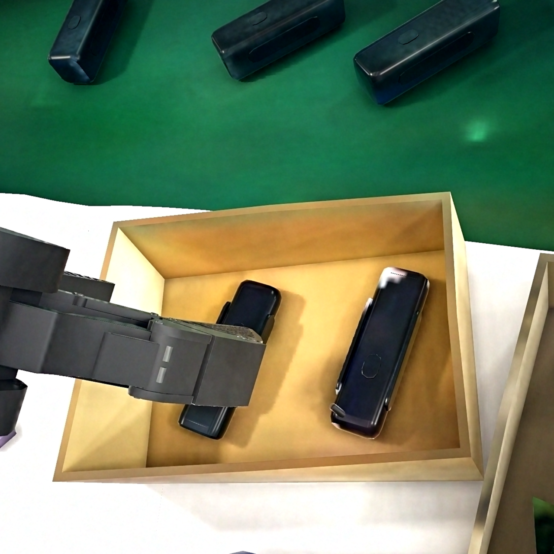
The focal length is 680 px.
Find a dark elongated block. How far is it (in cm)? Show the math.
Location: (389, 351)
Opposite edges: (351, 433), (406, 269)
Size in the image = √((406 - 351)² + (433 - 269)²) = 173 px
Physical size ≈ 9.4 cm
Distance from the camera = focal length × physical size / size in the image = 680 × 9.4 / 173 = 36.9 cm
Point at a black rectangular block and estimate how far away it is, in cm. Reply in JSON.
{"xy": [88, 47], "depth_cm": 53.5}
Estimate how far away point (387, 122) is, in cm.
45.9
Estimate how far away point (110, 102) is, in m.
0.539
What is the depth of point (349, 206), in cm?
35.8
